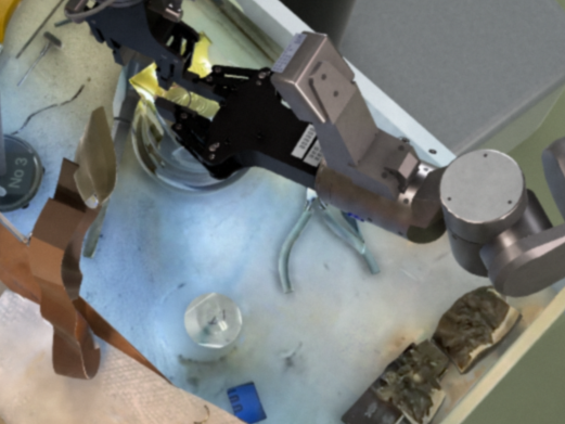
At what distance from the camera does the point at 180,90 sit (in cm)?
160.5

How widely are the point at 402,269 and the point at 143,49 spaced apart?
41.5cm

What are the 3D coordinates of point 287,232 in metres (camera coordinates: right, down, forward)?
(0.005, 0.018, 1.699)

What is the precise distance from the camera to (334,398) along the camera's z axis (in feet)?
5.435

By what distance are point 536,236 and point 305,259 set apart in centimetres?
41.0

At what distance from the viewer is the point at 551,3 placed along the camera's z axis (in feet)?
7.365

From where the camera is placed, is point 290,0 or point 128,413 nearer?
point 128,413

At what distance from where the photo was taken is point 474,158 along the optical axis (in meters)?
1.334

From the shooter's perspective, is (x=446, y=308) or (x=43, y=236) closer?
(x=43, y=236)

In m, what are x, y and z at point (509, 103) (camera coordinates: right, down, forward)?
(0.260, -0.125, 2.198)

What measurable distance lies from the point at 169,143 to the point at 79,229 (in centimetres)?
55.2

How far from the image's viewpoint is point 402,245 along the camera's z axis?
170.7cm

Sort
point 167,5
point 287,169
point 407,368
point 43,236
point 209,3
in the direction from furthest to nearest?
point 209,3
point 407,368
point 287,169
point 167,5
point 43,236

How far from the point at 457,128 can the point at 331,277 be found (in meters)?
0.536

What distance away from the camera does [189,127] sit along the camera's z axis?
56.29 inches

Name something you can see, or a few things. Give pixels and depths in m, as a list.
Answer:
- dark brown block (406, 386): 1.631 m
- pale green pliers (289, 245): 1.686 m
- clear round disc (218, 321): 1.658 m
- brown strap (50, 231): 1.051 m

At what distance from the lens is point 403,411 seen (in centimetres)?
163.5

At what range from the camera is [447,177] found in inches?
52.38
